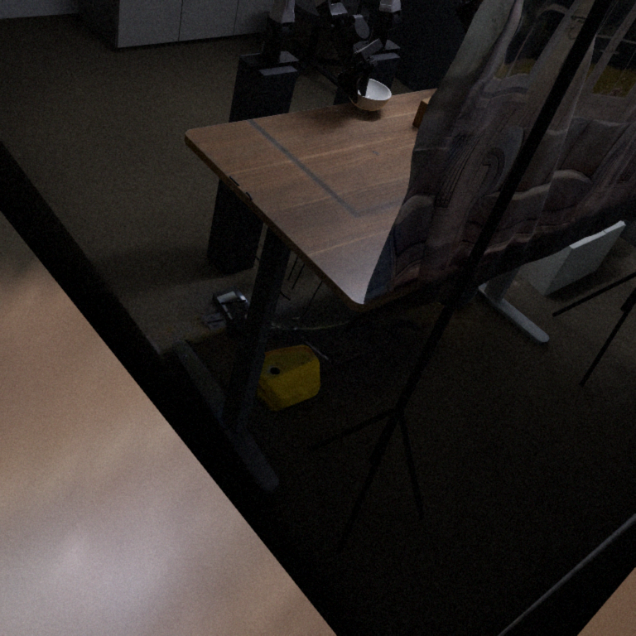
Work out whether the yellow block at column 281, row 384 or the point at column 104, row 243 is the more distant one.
The point at column 104, row 243 is the farther one.
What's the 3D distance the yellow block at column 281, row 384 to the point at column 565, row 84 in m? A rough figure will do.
Straight line: 1.4 metres.
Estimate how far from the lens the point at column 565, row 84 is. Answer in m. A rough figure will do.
Its depth is about 1.2 metres.
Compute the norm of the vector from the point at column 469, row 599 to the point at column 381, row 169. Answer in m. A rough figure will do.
It comes to 1.3 metres.
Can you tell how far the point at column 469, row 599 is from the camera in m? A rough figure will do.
It's 2.1 metres away.
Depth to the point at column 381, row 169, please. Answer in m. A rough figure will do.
2.0 metres from the camera.
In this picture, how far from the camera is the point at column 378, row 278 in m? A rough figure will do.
I'd estimate 1.6 metres.
